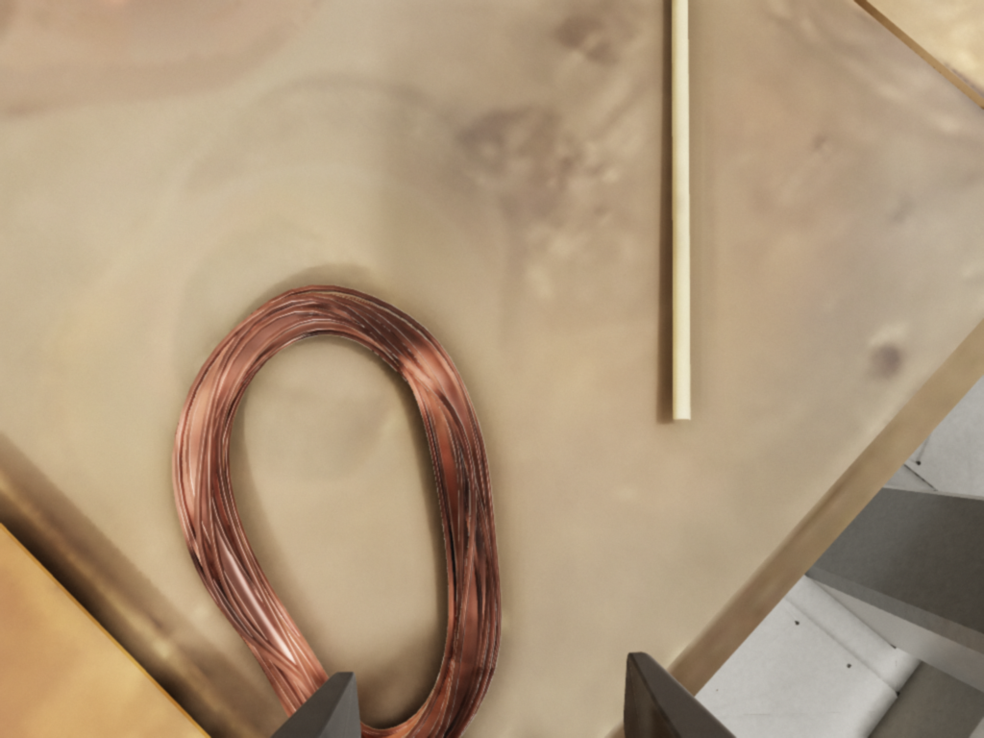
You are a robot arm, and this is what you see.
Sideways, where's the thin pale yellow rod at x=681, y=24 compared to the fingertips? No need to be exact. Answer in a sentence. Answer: I need to move sideways to line up with the thin pale yellow rod at x=681, y=24, and the move is 5 cm right.
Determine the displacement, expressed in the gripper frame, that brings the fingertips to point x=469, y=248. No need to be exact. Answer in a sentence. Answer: In gripper coordinates, the offset from the fingertips to point x=469, y=248 is 1 cm left, 6 cm up and 9 cm forward.
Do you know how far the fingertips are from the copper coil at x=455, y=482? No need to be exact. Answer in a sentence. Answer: The distance from the fingertips to the copper coil at x=455, y=482 is 5 cm.
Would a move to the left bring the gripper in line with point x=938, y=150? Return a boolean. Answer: false
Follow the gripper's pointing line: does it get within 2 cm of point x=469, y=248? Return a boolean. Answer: false
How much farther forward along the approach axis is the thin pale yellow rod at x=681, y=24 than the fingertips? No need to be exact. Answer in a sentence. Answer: Looking down the gripper's axis, the fingertips are behind the thin pale yellow rod at x=681, y=24 by 10 cm.
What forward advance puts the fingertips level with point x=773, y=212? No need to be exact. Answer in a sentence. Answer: The approach depth from the fingertips to point x=773, y=212 is about 9 cm.
